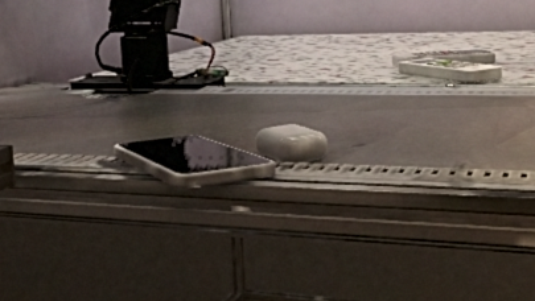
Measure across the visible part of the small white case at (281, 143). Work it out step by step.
Actual span ~ 5.8 cm
Edge pixels: (255, 143), (327, 143)
Apparent span = 327 - 255 = 72 px
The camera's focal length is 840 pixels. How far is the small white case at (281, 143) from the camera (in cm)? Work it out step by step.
Depth = focal length * actual span / apparent span = 840 * 5.8 / 72 = 67.7 cm
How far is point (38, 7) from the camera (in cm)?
125.2
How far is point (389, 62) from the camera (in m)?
1.245
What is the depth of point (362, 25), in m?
1.789
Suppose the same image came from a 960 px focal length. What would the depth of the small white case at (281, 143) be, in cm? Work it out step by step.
Depth = focal length * actual span / apparent span = 960 * 5.8 / 72 = 77.3 cm
